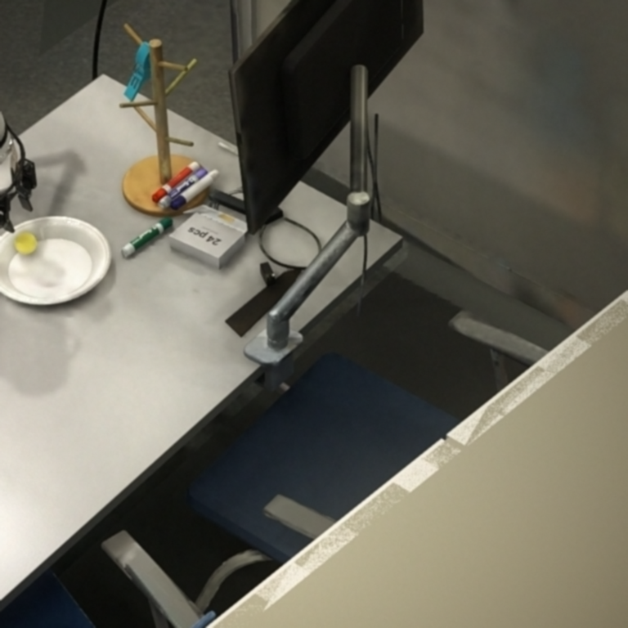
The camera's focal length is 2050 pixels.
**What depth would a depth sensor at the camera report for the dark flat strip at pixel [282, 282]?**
Approximately 374 cm.

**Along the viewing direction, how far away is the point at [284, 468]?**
Approximately 381 cm.

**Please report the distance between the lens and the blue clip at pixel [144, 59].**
Approximately 370 cm.

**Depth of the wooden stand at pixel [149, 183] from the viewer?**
Approximately 391 cm.

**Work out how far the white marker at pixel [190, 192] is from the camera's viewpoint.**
Approximately 386 cm.

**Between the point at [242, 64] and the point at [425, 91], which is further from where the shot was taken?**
The point at [425, 91].

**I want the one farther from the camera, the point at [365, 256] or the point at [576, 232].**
The point at [576, 232].

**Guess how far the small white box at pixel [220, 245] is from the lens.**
Approximately 377 cm.

